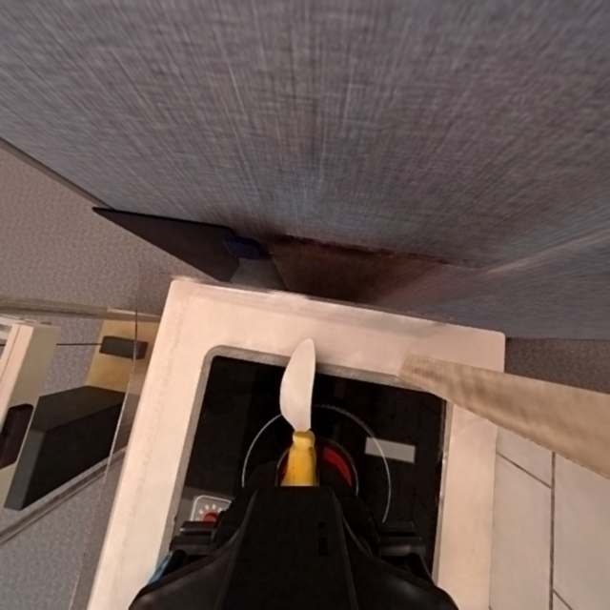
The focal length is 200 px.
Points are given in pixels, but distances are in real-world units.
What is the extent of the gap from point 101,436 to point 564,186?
3.168ft

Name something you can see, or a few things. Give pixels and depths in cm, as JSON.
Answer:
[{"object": "yellow handled knife", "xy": [300, 468], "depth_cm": 12.0}]

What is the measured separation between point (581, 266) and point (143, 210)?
1.507 ft

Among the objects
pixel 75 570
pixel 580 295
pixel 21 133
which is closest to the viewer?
pixel 21 133

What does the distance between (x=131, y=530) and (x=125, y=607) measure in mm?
49

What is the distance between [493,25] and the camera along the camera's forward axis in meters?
0.07

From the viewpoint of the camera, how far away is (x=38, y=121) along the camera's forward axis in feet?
0.44

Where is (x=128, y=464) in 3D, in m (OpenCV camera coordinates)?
(-0.138, 0.124, 0.158)

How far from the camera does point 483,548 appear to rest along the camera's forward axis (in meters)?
0.14

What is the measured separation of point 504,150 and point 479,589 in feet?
0.91

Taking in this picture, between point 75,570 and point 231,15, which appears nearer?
point 231,15

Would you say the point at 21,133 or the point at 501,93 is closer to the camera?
the point at 501,93

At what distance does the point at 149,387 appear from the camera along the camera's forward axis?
0.17 metres

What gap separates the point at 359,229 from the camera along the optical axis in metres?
0.20

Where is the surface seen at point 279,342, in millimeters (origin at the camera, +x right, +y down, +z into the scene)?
(-21, 31, 167)

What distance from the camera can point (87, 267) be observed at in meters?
0.87

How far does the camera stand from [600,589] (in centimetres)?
9.3

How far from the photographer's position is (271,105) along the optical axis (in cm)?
9.9
